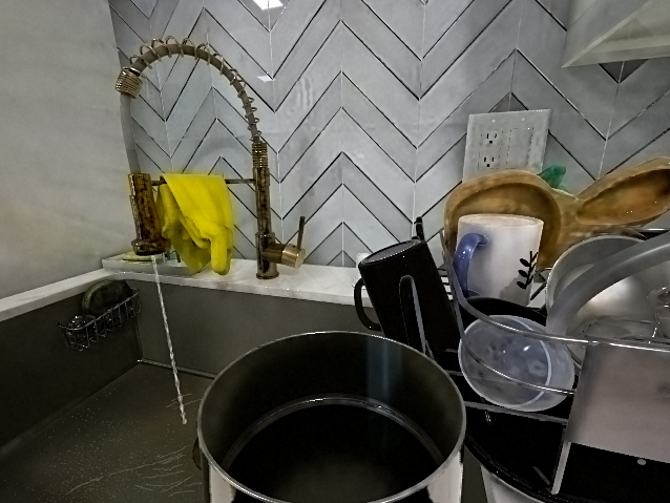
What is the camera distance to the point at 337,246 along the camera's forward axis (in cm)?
64.5

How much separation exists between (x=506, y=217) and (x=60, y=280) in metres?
0.833

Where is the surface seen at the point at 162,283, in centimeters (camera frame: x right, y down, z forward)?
(-38.6, 7.0, 62.8)

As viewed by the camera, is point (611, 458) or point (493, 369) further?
point (611, 458)

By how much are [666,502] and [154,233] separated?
0.571 m

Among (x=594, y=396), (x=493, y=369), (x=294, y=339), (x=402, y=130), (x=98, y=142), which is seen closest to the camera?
(x=294, y=339)

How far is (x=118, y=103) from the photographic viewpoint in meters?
0.683

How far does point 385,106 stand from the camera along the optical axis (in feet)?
1.780

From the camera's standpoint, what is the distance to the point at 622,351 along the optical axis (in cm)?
13.6

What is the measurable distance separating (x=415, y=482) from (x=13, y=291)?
0.761 m

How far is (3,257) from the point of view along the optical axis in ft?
1.677

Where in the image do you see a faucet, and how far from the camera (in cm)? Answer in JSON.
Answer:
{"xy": [266, 267], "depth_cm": 58.3}

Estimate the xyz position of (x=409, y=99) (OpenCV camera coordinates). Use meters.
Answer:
(0.138, -0.286, 0.528)

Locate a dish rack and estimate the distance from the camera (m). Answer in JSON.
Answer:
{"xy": [614, 376], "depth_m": 0.140}

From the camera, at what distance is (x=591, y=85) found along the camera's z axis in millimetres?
451

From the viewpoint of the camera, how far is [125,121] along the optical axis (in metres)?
0.384

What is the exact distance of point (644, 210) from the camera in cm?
32.2

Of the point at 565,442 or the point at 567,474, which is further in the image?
the point at 567,474

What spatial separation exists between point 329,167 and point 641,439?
56.2cm
